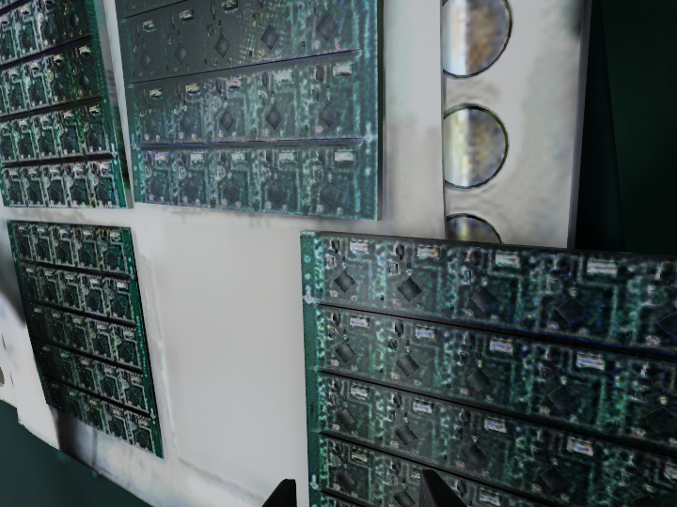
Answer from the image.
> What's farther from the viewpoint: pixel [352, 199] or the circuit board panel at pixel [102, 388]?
The circuit board panel at pixel [102, 388]
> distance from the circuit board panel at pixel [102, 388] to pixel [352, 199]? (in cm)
18.7 centimeters
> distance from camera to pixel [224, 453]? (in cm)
19.4 centimeters
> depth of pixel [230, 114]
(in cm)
14.8 centimeters
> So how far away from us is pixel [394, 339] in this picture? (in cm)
13.2 centimeters
